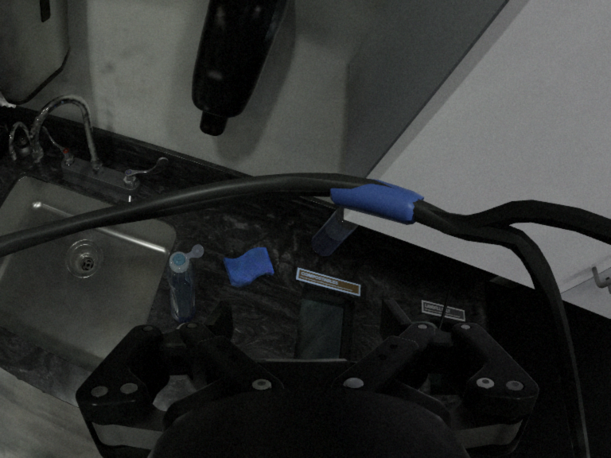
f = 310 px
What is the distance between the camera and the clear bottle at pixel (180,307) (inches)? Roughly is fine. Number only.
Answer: 19
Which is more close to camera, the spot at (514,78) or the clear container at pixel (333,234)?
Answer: spot at (514,78)
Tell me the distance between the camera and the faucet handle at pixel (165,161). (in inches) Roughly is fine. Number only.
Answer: 26
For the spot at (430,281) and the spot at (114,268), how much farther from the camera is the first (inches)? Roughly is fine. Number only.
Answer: 7
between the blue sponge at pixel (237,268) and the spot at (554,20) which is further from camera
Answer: blue sponge at pixel (237,268)
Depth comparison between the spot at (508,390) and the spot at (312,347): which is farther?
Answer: spot at (312,347)
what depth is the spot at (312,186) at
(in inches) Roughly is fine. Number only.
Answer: 4
